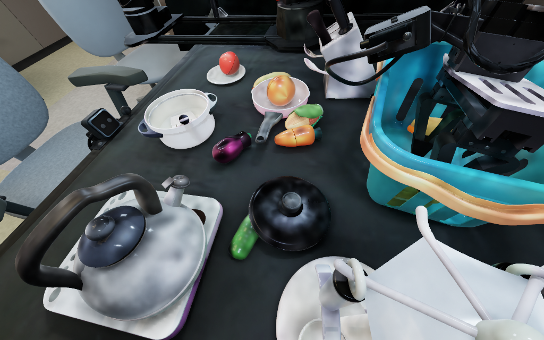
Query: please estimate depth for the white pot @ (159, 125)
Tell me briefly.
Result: It's about 40.3 cm away.
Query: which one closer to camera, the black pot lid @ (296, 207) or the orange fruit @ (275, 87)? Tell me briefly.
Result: the black pot lid
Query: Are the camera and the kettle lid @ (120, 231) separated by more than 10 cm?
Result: yes
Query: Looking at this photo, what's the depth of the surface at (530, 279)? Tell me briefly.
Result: 6.8 cm.
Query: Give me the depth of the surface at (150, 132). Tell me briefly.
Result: Its depth is about 35.2 cm.
